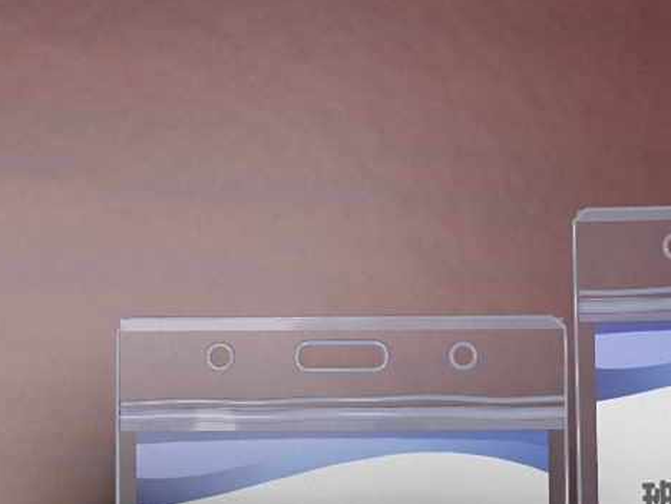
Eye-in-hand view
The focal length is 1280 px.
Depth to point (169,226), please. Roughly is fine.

Around 20 centimeters.

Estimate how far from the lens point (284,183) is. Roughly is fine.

The depth is 20 centimeters.

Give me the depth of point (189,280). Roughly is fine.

About 20 centimeters from the camera.

